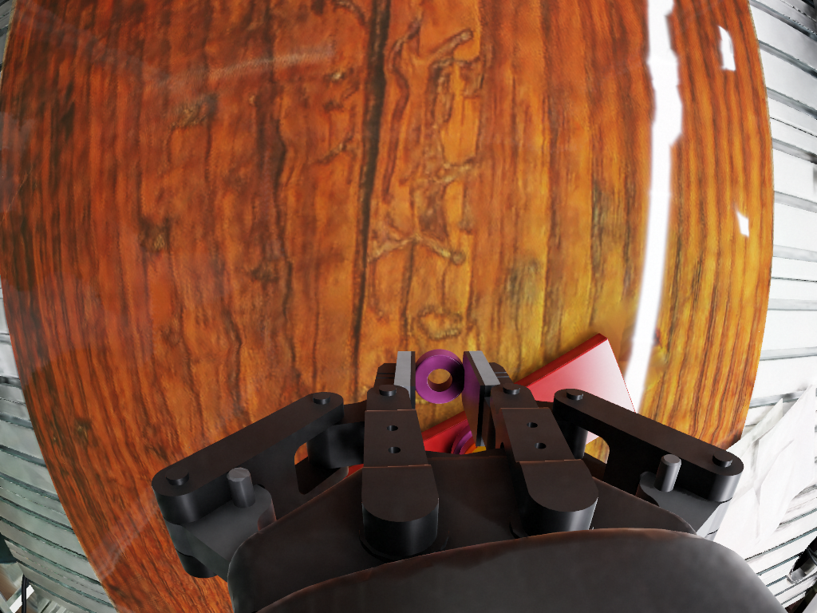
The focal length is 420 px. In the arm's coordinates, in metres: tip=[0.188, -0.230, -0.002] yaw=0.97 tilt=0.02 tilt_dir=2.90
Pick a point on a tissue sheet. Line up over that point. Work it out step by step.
Tissue sheet: pixel (785, 465)
Spot straight below the gripper: (430, 330)
Error right in the image ≈ 0.320 m
Error up in the image ≈ -0.127 m
Image right, in the arm's axes = (cos(yaw), sin(yaw)) = (cos(0.97), sin(0.97)) = (0.565, 0.825)
Image up, in the arm's axes = (-sin(yaw), cos(yaw)) = (-0.825, 0.565)
Move = error right * image right + error up * image up = 0.320 * (0.565, 0.825) + (-0.127) * (-0.825, 0.565) = (0.286, 0.192) m
New position = tip + move = (0.188, -0.230) + (0.286, 0.192) = (0.474, -0.038) m
Length of the move = sqrt(0.286^2 + 0.192^2) = 0.344 m
Lined up already (within 0.02 m)? 0.344 >= 0.02, so no
